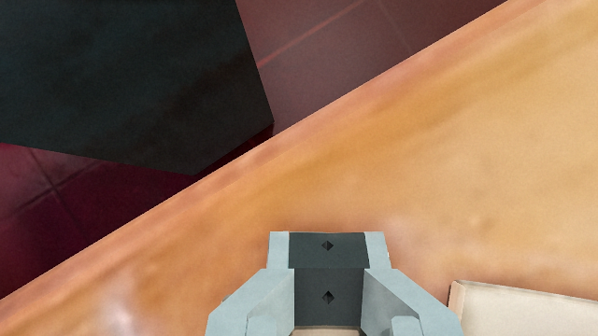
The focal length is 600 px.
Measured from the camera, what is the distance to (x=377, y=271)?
13.6 cm

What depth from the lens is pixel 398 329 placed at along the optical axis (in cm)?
11.8

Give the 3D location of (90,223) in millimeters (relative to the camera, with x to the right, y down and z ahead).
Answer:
(-299, 80, 858)

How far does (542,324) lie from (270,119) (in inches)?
26.65

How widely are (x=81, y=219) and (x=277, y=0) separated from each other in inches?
16.71

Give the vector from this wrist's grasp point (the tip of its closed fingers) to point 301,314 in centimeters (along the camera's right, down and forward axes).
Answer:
(-0.6, 1.4, -1.4)

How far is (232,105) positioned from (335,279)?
449 millimetres

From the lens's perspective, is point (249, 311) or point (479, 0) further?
point (479, 0)

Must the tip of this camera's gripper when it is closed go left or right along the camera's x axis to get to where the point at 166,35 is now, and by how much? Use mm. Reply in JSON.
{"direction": "left", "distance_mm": 75}

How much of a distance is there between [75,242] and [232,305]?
2.615ft

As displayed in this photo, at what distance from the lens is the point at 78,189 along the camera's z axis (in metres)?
0.860

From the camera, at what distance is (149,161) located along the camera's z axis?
57.4cm

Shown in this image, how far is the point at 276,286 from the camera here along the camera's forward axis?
0.131 meters

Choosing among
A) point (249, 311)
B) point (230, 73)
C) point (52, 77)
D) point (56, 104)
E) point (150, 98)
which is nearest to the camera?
point (249, 311)

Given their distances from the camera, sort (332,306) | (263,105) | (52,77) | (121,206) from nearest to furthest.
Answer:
(332,306) < (52,77) < (263,105) < (121,206)

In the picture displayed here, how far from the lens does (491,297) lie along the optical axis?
0.497ft

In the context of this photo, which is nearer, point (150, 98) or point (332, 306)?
point (332, 306)

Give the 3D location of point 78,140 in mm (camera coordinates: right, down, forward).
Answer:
(-139, -17, 379)

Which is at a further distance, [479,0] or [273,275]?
[479,0]

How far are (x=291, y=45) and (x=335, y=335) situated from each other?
0.752m

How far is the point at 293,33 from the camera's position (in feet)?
2.854

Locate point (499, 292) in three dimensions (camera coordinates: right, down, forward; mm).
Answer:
(51, 32, 152)

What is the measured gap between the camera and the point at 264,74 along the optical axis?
2.846 ft

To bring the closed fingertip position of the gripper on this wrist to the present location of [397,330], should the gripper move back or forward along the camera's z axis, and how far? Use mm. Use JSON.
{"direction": "back", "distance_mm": 40}

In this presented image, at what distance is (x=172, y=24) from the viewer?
300 mm

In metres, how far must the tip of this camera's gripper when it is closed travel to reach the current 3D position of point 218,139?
0.556

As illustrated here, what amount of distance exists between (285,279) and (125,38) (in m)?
0.186
